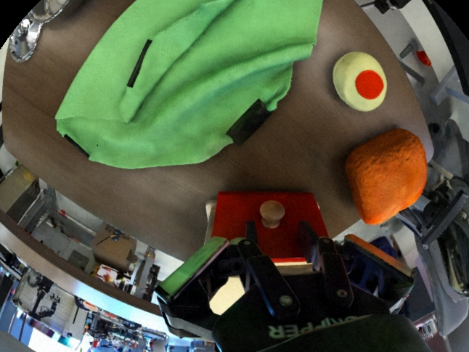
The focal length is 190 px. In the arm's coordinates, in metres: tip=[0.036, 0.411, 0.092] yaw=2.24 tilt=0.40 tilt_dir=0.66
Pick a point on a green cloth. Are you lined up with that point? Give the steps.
Green cloth: at (202, 67)
Going straight down, the gripper lands at: (274, 219)
Error right in the picture ~ -0.067 m
Error up in the picture ~ 0.128 m
Picture right, in the arm's axes = (cos(yaw), sin(yaw)) = (cos(2.24), sin(2.24)) = (-0.620, 0.784)
Picture up, in the arm's axes = (-sin(yaw), cos(yaw)) = (-0.784, -0.620)
Move = error right * picture right + error up * picture up = -0.067 * (-0.620, 0.784) + 0.128 * (-0.784, -0.620) = (-0.059, -0.132) m
Goal = tip + move = (0.036, 0.411) + (-0.059, -0.132) = (-0.023, 0.279) m
Length of the move = sqrt((-0.059)**2 + (-0.132)**2) = 0.145 m
Lined up (within 0.02 m)? 0.145 >= 0.02, so no
